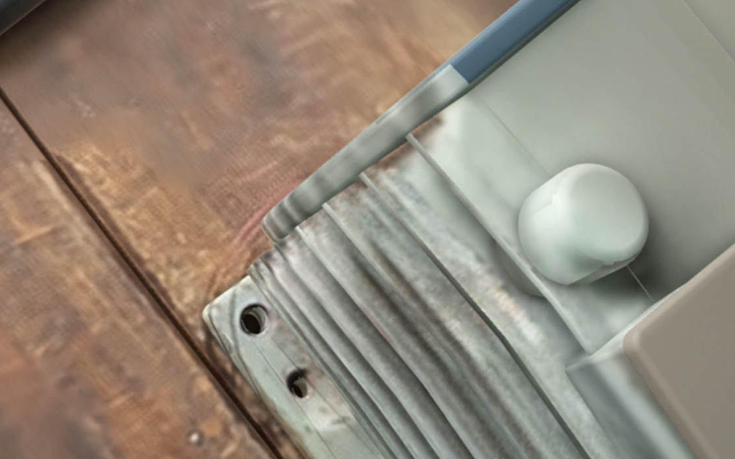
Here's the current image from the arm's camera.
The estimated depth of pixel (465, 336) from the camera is 32.1 cm.
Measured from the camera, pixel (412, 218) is 30.8 cm away.
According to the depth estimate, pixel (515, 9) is 30.8 cm from the camera.
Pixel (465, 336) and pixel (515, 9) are 12.5 cm apart.
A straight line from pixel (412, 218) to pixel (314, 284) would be 5.5 cm long.
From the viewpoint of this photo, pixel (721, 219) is 30.9 cm away.
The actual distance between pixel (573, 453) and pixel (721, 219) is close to 10.5 cm.
